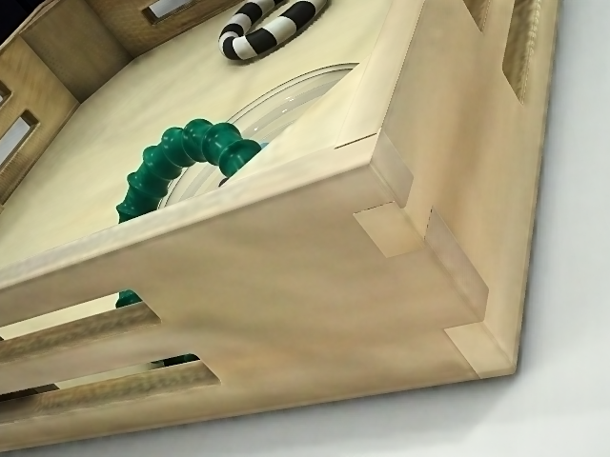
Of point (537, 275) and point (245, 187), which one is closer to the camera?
point (245, 187)

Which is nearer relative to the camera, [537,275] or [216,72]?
[537,275]

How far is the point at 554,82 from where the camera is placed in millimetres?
214

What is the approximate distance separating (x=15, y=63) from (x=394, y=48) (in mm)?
348

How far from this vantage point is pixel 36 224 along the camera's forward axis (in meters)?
0.364

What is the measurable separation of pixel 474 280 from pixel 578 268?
1.17 inches

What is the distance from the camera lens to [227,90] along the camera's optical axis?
0.347 meters

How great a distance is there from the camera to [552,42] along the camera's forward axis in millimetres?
221

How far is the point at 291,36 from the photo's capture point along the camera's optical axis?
1.148ft

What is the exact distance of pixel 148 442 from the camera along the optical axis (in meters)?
0.202

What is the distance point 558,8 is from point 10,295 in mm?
165

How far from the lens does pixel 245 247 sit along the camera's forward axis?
14.6 centimetres

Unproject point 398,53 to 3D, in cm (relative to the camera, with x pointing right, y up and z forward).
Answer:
(1.6, 3.1, 14.5)

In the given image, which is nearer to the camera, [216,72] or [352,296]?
[352,296]

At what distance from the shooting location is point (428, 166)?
0.141 meters

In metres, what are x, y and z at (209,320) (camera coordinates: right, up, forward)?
(-0.019, -0.018, 0.164)

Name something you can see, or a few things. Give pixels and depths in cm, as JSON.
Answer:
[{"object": "dark green ring", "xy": [153, 169], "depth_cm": 21.4}]

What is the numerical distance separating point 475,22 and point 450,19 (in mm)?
20
